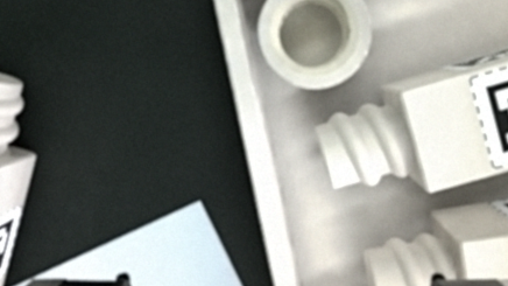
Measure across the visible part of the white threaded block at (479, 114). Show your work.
Actual size: about 3.5 cm
Endpoints: (464, 60), (495, 173)
Size in the image = sqrt((495 - 464)^2 + (173 - 60)^2) = 117 px
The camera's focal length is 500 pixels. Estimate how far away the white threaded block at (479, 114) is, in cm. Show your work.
Distance from the camera = focal length * actual size / size in the image = 500 * 3.5 / 117 = 15.0 cm
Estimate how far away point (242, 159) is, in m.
0.18
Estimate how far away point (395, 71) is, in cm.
16.6
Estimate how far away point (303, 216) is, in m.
0.17
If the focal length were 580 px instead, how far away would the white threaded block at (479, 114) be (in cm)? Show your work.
Distance from the camera = focal length * actual size / size in the image = 580 * 3.5 / 117 = 17.4 cm
